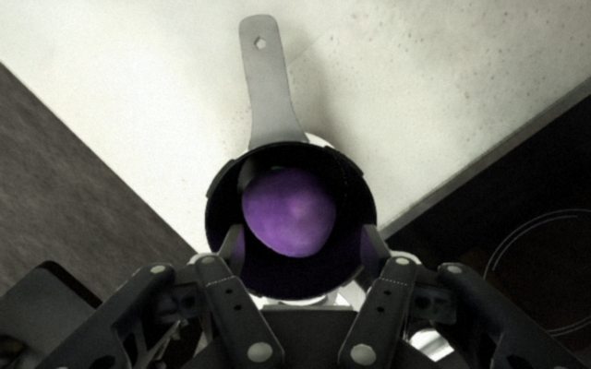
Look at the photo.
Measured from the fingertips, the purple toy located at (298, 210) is 47 mm away.
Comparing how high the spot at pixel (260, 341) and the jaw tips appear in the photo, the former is lower.
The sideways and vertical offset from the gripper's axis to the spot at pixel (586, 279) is 280 mm right and 98 mm down.
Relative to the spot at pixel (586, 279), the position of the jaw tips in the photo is higher.
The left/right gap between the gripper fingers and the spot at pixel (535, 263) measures 225 mm right.
